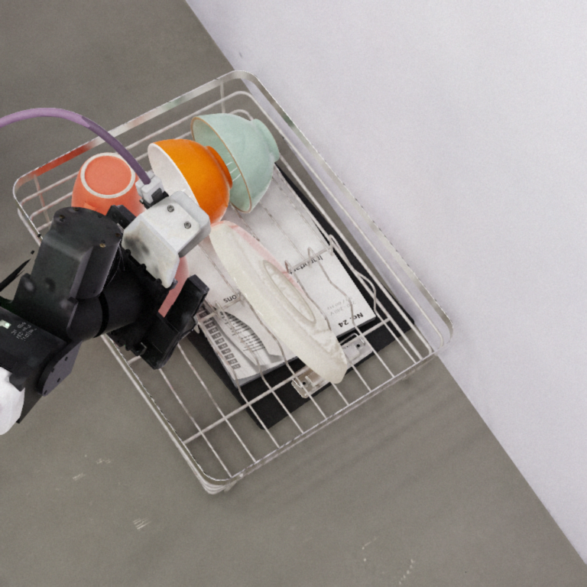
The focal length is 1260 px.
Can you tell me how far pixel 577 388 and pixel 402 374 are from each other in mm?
184

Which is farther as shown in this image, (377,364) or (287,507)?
(377,364)

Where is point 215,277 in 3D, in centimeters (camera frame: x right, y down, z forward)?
(-8.8, -1.9, 141.7)

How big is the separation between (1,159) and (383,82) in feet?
1.619

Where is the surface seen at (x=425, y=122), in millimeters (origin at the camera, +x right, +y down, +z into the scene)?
(126, -163, 1202)

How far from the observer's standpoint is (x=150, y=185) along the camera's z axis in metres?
1.066

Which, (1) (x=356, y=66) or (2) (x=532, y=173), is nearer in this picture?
(2) (x=532, y=173)

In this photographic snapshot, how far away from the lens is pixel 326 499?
1.326 m

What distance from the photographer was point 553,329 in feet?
3.827

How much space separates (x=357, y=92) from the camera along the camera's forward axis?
1.299m

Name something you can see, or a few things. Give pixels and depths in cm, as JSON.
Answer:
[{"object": "cream plate", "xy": [289, 299], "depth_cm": 128.6}, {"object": "metal wire dish rack", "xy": [215, 484], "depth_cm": 121.3}]

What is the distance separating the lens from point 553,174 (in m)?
1.050

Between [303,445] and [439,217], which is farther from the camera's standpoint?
[303,445]

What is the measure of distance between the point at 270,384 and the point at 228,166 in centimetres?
26.5

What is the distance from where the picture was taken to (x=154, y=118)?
4.996 feet

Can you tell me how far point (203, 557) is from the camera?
1.285m

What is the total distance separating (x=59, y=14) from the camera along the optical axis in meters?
1.579

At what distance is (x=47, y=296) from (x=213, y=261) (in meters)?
0.437
